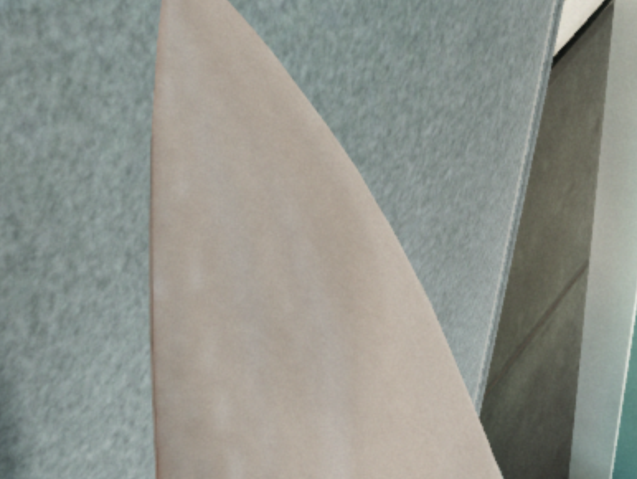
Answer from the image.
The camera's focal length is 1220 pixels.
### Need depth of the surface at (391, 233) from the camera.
It's about 13.4 cm away.

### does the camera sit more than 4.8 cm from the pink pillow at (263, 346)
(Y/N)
Y

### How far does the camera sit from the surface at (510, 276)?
Its depth is about 174.9 cm.

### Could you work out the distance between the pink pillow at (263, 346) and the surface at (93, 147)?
About 20.0 cm.

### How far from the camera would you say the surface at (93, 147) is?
About 30.0 cm.

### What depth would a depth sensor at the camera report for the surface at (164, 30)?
12.1 cm or so.

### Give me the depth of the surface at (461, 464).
Roughly 12.4 cm.

